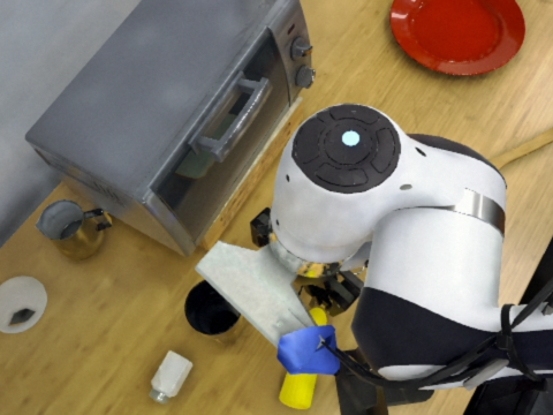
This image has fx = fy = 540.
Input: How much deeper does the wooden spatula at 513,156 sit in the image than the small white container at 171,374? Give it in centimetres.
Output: It's 15.4 cm farther away.
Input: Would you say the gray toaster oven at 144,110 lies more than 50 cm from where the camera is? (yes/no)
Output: yes
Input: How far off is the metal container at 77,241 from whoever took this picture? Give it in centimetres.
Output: That's 84.5 cm.
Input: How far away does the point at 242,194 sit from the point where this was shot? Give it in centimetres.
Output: About 90.1 cm from the camera.
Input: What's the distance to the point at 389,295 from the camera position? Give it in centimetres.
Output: 36.3 cm.
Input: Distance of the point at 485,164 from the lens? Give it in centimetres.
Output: The camera is 39.8 cm from the point at 485,164.
